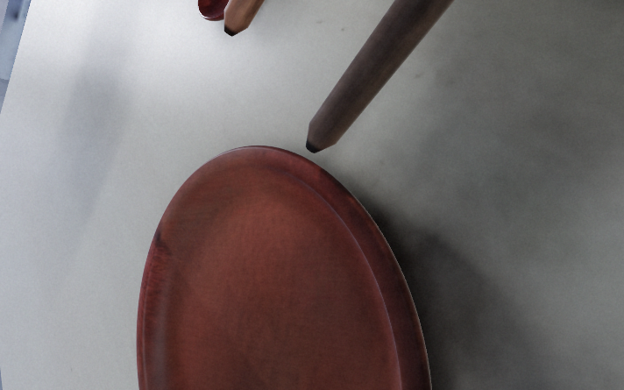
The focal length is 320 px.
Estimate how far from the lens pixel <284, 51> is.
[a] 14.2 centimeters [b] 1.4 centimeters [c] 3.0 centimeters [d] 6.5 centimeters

[a] 14.2 centimeters

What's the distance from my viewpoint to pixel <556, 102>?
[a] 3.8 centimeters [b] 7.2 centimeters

[b] 7.2 centimeters

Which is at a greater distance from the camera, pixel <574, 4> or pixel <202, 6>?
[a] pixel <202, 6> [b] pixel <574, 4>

[a] pixel <202, 6>

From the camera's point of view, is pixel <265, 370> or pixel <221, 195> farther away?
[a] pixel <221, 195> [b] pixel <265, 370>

[a] pixel <221, 195>

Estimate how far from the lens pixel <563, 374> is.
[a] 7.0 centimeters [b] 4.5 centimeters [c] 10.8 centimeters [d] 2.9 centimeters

[a] 7.0 centimeters

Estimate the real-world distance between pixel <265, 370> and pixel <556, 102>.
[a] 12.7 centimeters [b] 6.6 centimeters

[a] 12.7 centimeters

